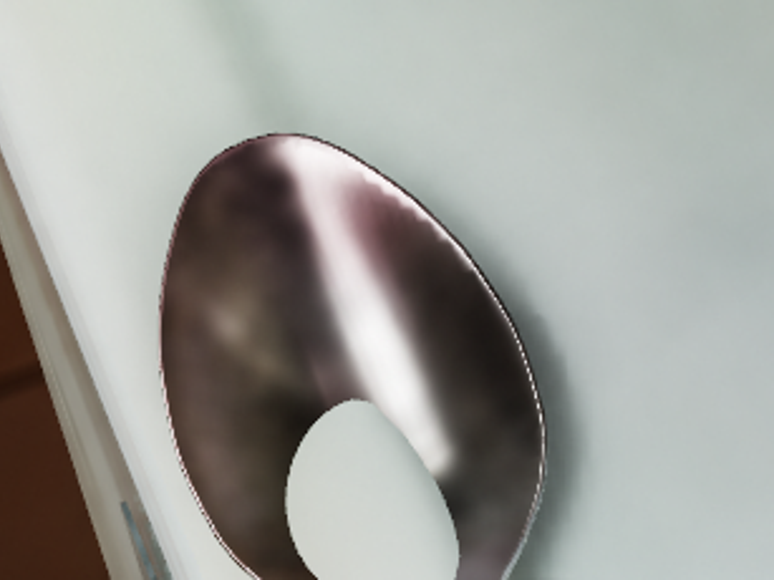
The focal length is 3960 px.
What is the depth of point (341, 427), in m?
0.350
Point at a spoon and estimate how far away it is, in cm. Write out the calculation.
Position in the image: (250, 250)
Endpoints: (158, 355), (526, 355)
Span in pixels = 526 - 158 = 368 px
True span ≈ 3.2 cm
Depth = focal length * true span / span in pixels = 3960 * 3.2 / 368 = 34.4 cm
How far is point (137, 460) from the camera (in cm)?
36.5
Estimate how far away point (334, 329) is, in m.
0.354
